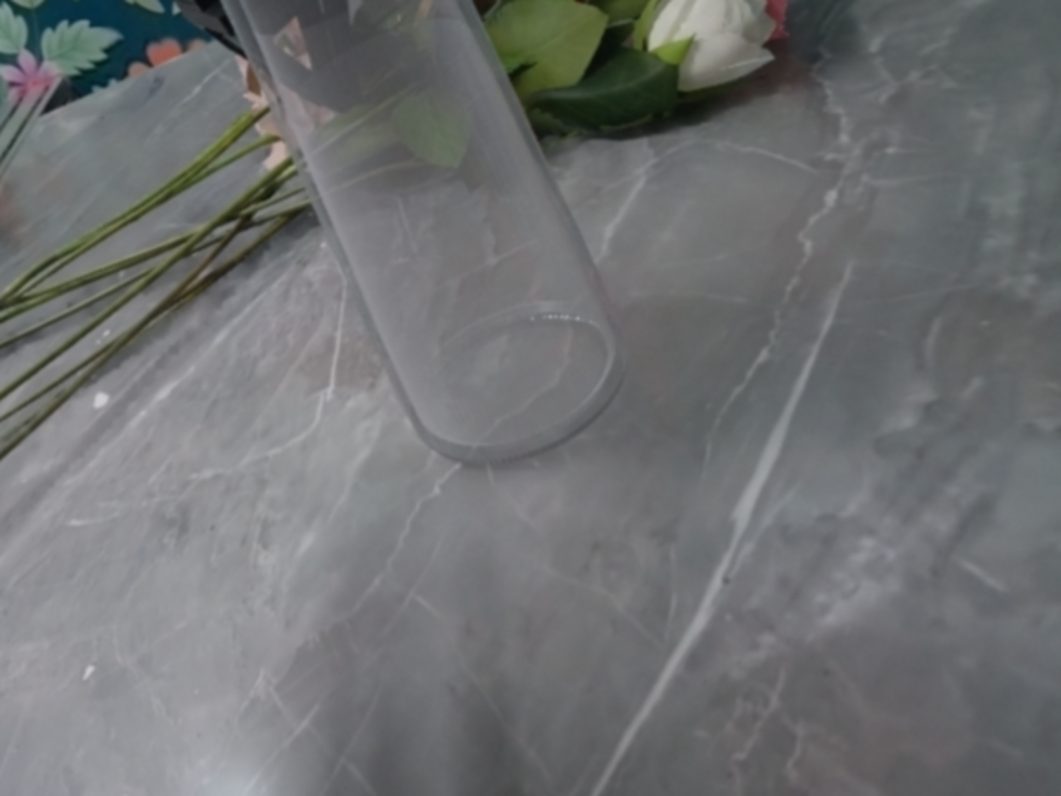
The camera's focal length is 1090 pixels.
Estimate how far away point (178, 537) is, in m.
0.435
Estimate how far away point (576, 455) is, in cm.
37.6
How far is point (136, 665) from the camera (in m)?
0.390
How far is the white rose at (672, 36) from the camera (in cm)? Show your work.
True size ~ 11.6 cm
Endpoints: (515, 77), (766, 13)
Apparent size = sqrt((766 - 515)**2 + (77 - 13)**2) = 259 px
Depth = focal length * true size / apparent size = 1090 * 11.6 / 259 = 48.8 cm
